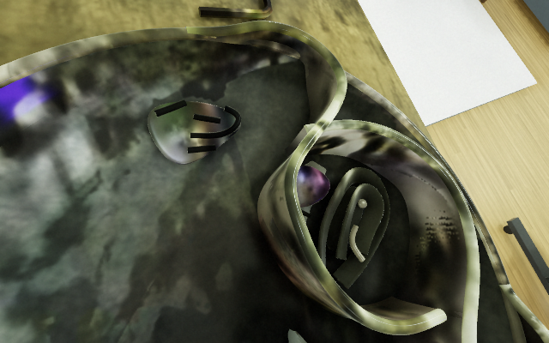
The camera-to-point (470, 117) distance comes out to 1546 mm.
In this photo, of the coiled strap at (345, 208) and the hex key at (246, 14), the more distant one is the hex key.
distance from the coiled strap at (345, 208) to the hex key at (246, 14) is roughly 174 mm
